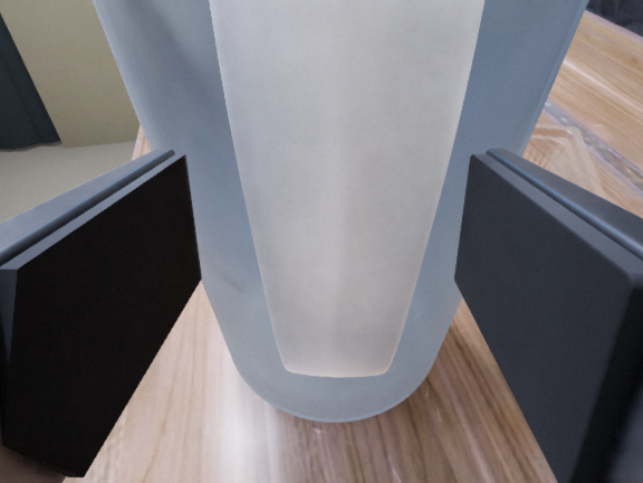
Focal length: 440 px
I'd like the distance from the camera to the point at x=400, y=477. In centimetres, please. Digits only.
22.2
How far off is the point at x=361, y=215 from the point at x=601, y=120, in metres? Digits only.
0.536
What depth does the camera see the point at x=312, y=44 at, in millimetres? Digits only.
48
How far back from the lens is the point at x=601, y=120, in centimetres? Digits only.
48.6
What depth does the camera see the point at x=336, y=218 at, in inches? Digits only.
2.6
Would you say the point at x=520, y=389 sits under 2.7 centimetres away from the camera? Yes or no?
No.
